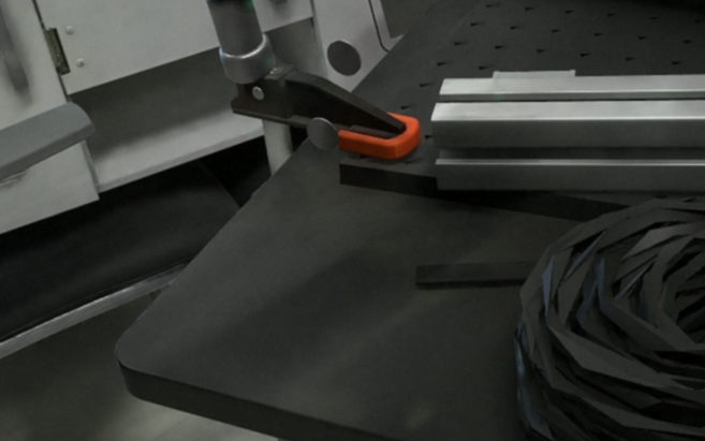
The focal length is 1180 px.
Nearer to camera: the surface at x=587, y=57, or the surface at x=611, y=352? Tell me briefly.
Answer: The surface at x=611, y=352, I think.
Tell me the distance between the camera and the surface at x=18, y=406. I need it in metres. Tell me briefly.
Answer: Close to 1.671 m.
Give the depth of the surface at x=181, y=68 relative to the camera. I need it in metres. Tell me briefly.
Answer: About 1.297 m from the camera.
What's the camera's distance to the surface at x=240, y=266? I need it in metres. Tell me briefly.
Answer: Looks like 0.568 m.
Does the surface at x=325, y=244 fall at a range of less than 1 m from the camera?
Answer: Yes
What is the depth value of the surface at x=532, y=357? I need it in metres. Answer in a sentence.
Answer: It's roughly 0.436 m from the lens.
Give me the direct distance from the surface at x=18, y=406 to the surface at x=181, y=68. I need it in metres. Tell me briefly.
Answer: approx 0.642 m
